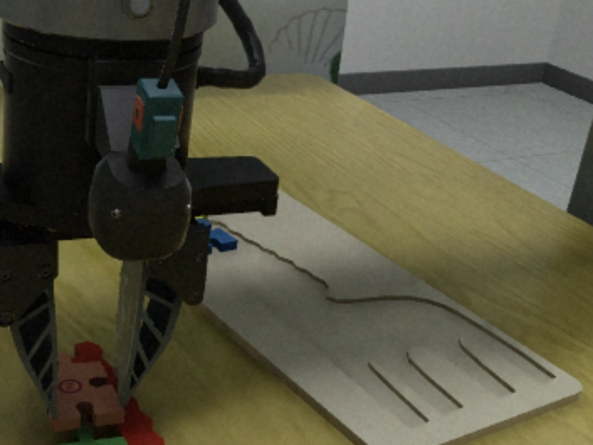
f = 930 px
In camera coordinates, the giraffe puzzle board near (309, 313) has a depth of 51.2 cm.
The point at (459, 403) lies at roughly 44.7 cm from the camera.
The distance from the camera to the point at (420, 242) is 62.2 cm.
